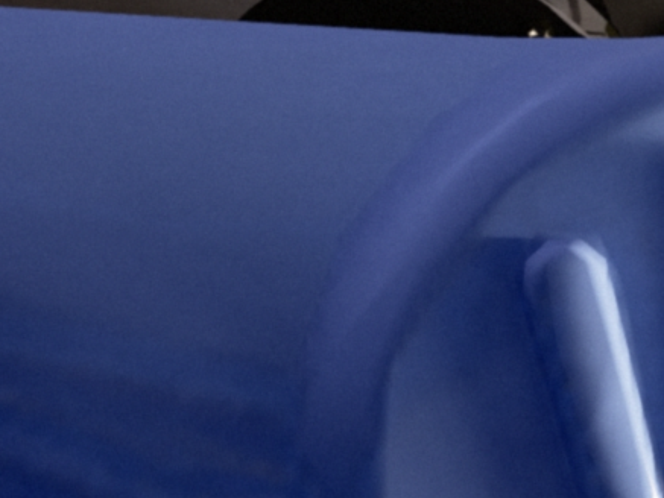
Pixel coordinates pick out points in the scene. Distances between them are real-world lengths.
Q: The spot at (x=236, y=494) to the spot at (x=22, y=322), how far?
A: 1.3 centimeters
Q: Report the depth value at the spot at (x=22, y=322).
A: 9.3 centimeters
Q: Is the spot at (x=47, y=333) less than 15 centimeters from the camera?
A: yes
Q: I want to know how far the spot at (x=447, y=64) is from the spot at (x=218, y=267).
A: 1.8 centimeters
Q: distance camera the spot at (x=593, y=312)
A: 8.5 centimeters
